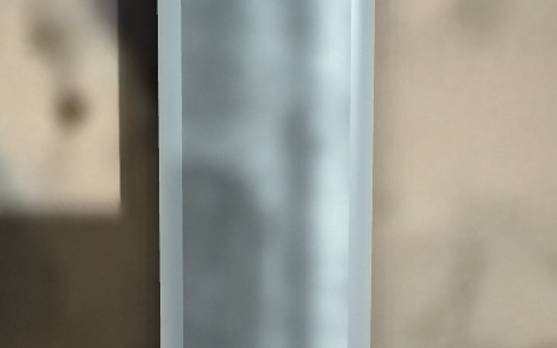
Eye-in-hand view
Query: What is the distance between the camera and the surface at column 304, row 76? Use centimeters. Reply in plain English.
Result: 8.1 cm.
Query: the surface at column 169, row 277 further than 21 cm from cam
Write 1 for yes and 0 for no.
Result: 0
Query: Give me the range from the camera to the surface at column 169, row 272. Use centimeters. Reply in plain English.
Result: About 8.3 cm from the camera.
